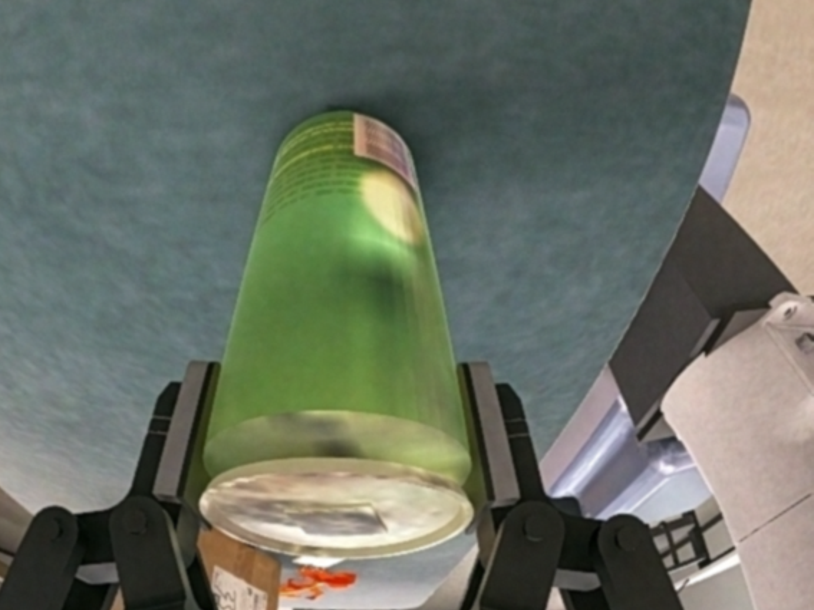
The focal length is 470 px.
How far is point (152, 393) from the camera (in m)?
0.298
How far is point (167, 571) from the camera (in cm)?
6.2
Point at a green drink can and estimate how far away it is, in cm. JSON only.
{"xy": [339, 379], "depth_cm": 8.0}
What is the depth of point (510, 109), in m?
0.179
